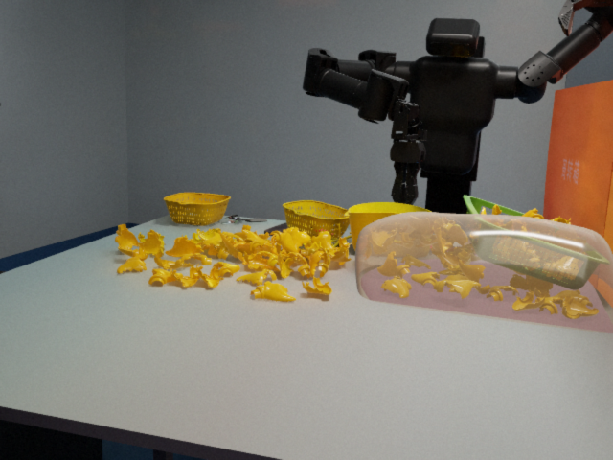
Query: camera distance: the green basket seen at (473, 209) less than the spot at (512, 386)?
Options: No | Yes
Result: No
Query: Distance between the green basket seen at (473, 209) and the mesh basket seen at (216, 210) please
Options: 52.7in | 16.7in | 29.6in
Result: 29.6in
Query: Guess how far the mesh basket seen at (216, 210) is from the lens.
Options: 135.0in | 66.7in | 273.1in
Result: 66.7in
